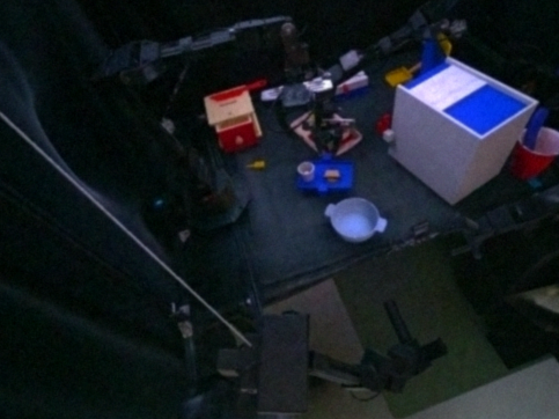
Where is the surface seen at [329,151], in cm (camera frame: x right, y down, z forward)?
(15.7, -18.2, 100.8)

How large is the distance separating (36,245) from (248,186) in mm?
590

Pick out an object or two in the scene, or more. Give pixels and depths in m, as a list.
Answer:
- large box [479, 141]: 0.639 m
- white rectangular board [446, 82]: 0.753 m
- wooden drawer box [226, 107]: 1.068 m
- blue tray [315, 184]: 0.919 m
- light blue bowl [361, 226]: 0.852 m

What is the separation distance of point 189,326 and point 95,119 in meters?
0.55

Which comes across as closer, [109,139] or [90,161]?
[90,161]

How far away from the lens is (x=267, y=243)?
2.879 feet

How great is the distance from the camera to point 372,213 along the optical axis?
2.765ft

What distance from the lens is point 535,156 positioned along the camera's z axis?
0.77 metres

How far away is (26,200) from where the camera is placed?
1.300ft

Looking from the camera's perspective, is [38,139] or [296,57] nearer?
[38,139]

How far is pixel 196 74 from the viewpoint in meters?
1.11

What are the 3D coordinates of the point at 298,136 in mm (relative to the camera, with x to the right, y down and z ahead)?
(64, -246, 1091)

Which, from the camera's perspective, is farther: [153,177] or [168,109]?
[168,109]

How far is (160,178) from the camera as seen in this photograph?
3.438 ft

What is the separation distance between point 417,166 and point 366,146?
7.66 inches

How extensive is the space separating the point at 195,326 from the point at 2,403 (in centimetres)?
44.7

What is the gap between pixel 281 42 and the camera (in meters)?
0.61

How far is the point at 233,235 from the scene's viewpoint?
36.00 inches
